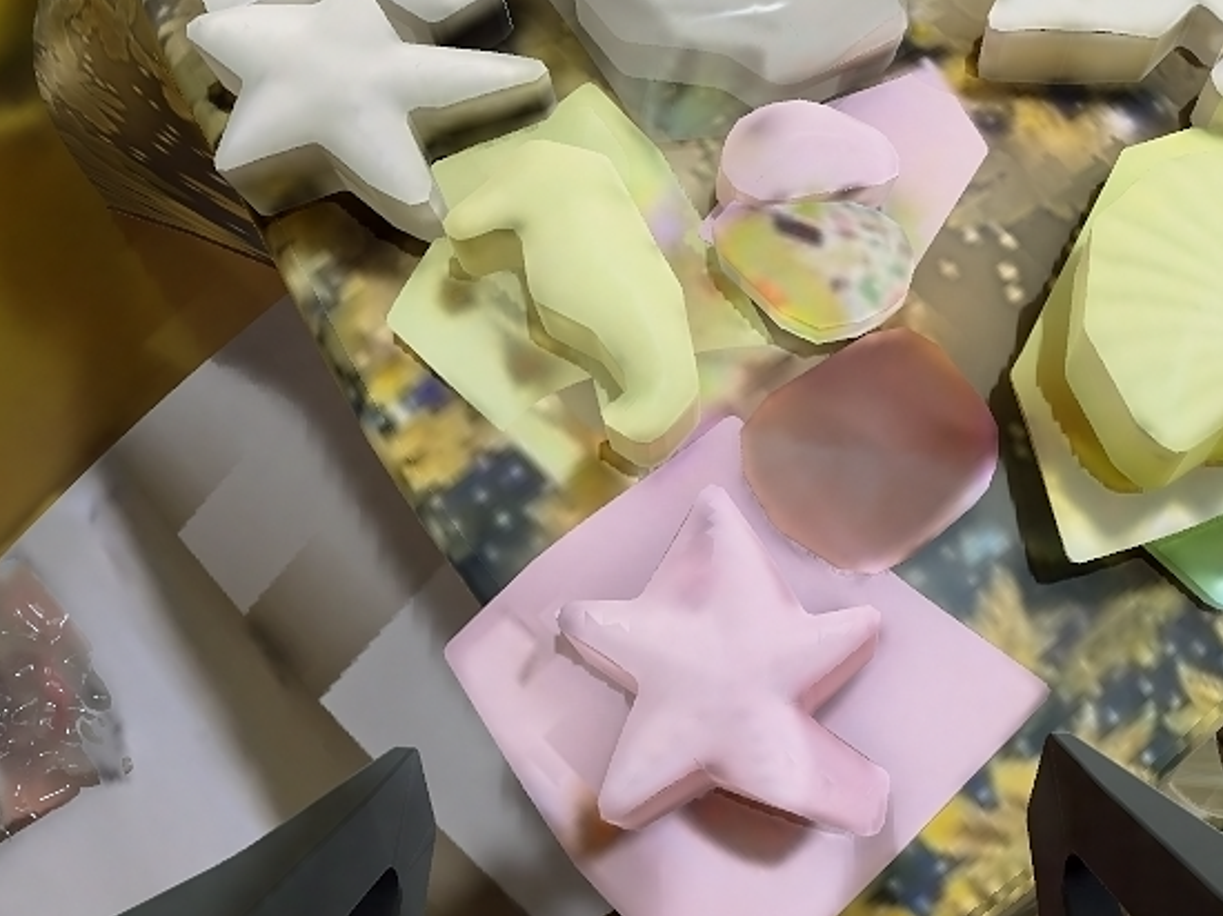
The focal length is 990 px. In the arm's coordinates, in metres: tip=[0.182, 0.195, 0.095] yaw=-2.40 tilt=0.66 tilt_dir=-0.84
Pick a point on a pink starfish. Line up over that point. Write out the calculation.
Pink starfish: at (797, 754)
Going straight down, the gripper lands at: (729, 759)
Gap right in the image ≈ 0.011 m
Gap up in the image ≈ 0.001 m
Image right, in the arm's axes = (cos(yaw), sin(yaw)) = (cos(-2.40), sin(-2.40)) = (-0.737, -0.675)
Image up, in the arm's axes = (-sin(yaw), cos(yaw)) = (0.675, -0.737)
Move = gap right · image right + gap up · image up = 0.011 · (-0.737, -0.675) + 0.001 · (0.675, -0.737) = (-0.007, -0.008) m
Target = tip + move = (0.182, 0.195) + (-0.007, -0.008) = (0.175, 0.187) m
Length of the move = √((-0.007)² + (-0.008)²) = 0.011 m
Already lined up (within 0.02 m)? 0.011 < 0.02, so yes
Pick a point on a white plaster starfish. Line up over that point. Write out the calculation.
White plaster starfish: at (381, 78)
Going straight down, the gripper lands at: (729, 759)
Gap right in the image ≈ -0.070 m
Gap up in the image ≈ 0.126 m
Image right, in the arm's axes = (cos(yaw), sin(yaw)) = (cos(-2.40), sin(-2.40)) = (-0.737, -0.675)
Image up, in the arm's axes = (-sin(yaw), cos(yaw)) = (0.675, -0.737)
Move = gap right · image right + gap up · image up = -0.070 · (-0.737, -0.675) + 0.126 · (0.675, -0.737) = (0.137, -0.046) m
Target = tip + move = (0.182, 0.195) + (0.137, -0.046) = (0.319, 0.149) m
Length of the move = √(0.137² + (-0.046)²) = 0.145 m
Already lined up (within 0.02 m)? 0.145 ≥ 0.02, so no
